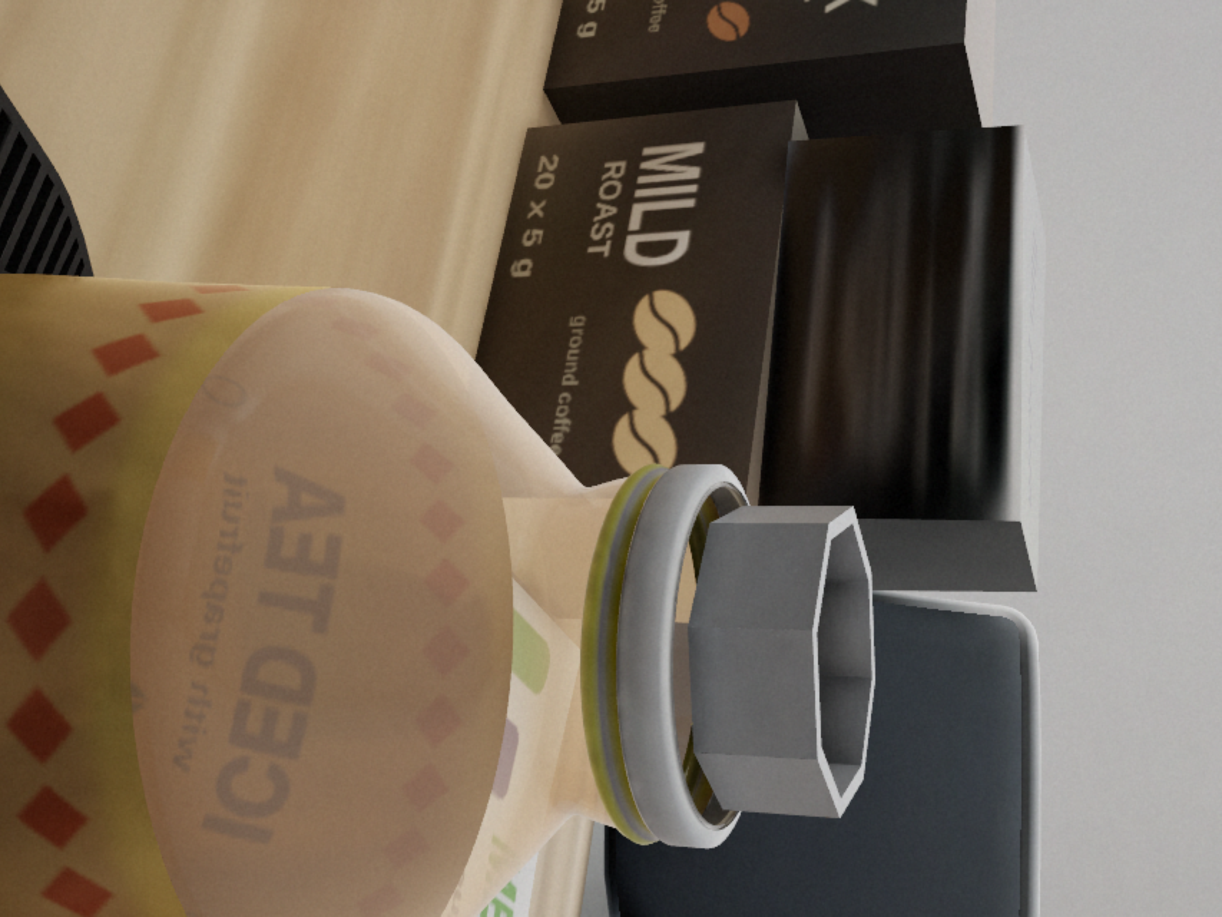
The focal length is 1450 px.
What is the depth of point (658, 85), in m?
0.525
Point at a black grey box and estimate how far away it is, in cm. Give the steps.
Pixel: (890, 430)
Endpoints: (896, 590), (908, 133)
Size in the image = √((908 - 896)² + (590 - 133)²) = 457 px
Actual size ≈ 14.7 cm
Distance from the camera = focal length × actual size / size in the image = 1450 × 14.7 / 457 = 46.6 cm
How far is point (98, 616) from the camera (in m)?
0.106
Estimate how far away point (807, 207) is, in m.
0.465
